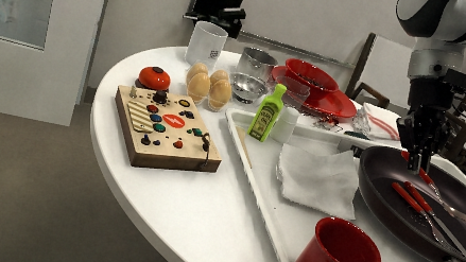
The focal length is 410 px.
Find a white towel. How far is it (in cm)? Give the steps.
Location: (335, 188)
Opposite edges: (277, 177), (358, 185)
Size in the image = √((358 - 277)² + (185 - 177)²) = 81 px
True size ≈ 13.9 cm
Distance from the camera = focal length × true size / size in the image = 410 × 13.9 / 81 = 70.4 cm
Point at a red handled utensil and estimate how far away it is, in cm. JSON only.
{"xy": [451, 212], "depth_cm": 69.6}
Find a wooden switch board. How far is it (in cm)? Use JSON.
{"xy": [161, 129], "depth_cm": 67.8}
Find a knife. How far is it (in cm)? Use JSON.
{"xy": [408, 186], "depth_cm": 88.1}
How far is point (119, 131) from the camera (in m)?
0.69
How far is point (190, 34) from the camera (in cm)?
192.6
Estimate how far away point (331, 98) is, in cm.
118.8
